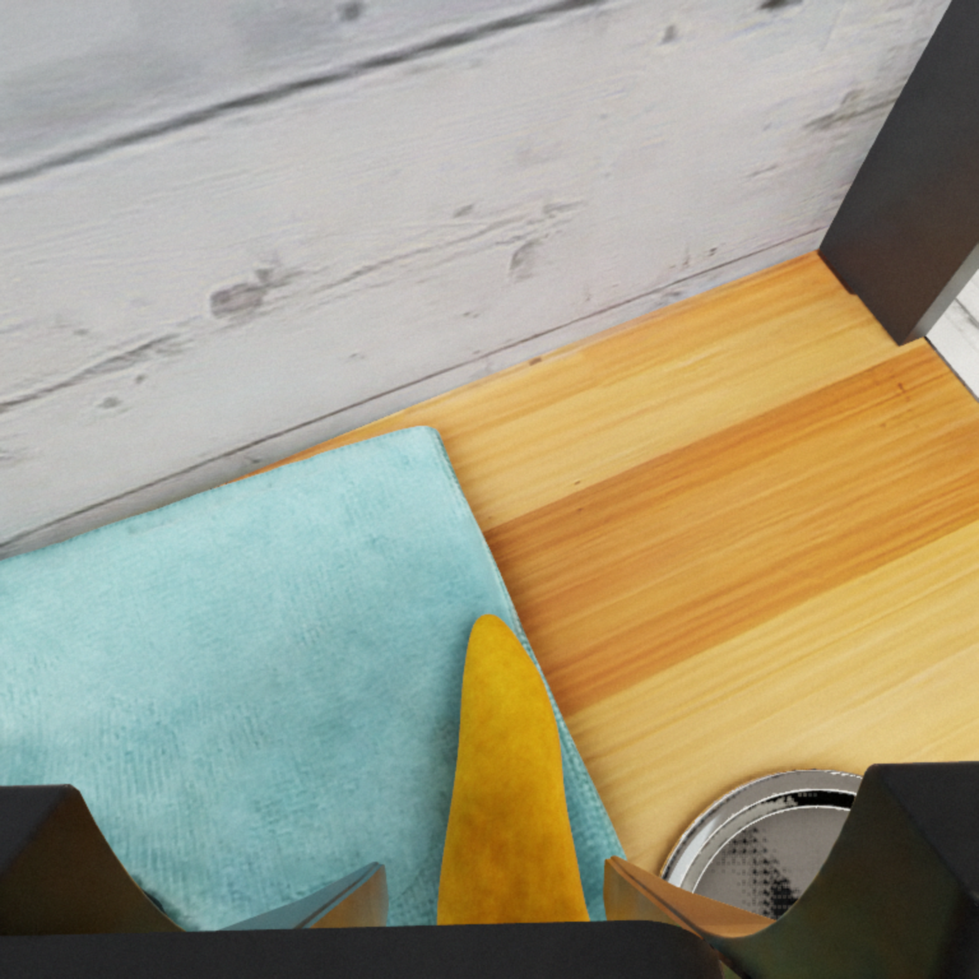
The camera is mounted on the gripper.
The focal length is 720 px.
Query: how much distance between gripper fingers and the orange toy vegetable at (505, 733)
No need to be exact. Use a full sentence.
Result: The orange toy vegetable lies roughly 0.03 m from the fingertips.
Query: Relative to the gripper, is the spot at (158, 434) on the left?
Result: yes
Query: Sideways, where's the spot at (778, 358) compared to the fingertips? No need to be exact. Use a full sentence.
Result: With respect to the gripper tips, the lateral displacement of the spot at (778, 358) is 0.10 m right.
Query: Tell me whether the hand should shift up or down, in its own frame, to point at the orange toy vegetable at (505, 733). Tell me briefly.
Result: It's up in the gripper's frame.
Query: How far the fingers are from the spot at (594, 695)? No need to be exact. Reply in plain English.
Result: Straight-line range from the fingertips to the spot at (594, 695): 0.07 m.
